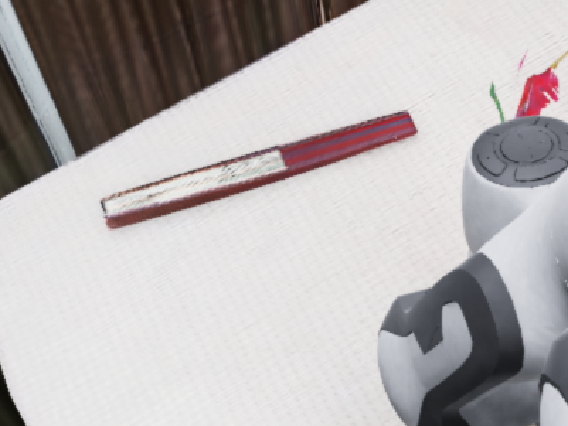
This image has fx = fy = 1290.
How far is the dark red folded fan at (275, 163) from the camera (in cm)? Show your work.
Actual span ≈ 32.2 cm
Endpoints: (105, 214), (414, 123)
Span in pixels = √((414 − 105)² + (214 − 123)²) = 322 px
Depth = focal length × actual span / span in pixels = 1290 × 32.2 / 322 = 129.0 cm
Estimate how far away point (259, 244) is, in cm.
126.1
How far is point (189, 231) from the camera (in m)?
1.29
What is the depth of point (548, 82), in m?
1.10
